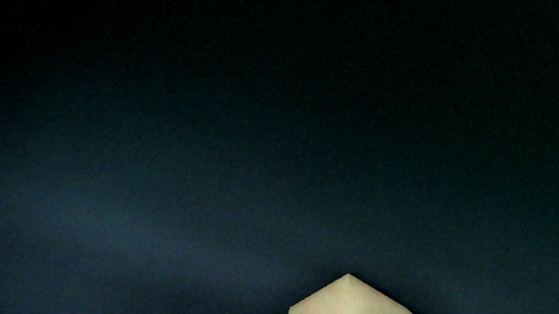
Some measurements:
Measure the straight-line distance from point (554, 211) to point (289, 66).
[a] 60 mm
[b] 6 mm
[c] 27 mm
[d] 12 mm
a
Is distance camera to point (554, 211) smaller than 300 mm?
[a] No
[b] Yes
b
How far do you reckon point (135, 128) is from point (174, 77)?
13 mm
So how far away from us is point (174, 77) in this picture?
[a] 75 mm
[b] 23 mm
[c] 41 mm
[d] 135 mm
d
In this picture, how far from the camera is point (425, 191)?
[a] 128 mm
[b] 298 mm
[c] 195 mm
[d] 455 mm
a
